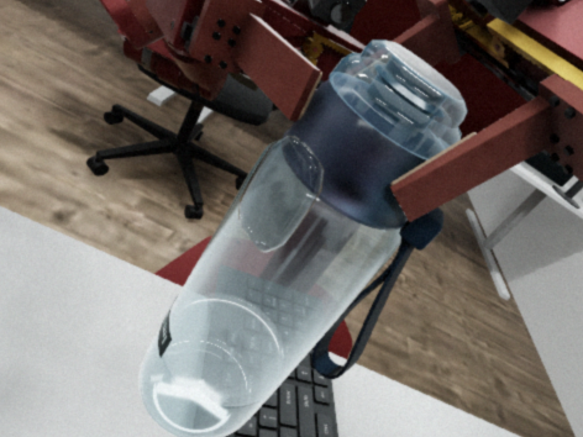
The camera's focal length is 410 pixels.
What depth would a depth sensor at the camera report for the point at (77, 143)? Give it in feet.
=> 5.7 feet.
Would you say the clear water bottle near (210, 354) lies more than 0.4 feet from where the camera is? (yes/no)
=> Yes.
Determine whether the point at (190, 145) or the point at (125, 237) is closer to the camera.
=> The point at (125, 237).
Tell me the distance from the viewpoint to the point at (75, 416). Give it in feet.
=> 1.1 feet.
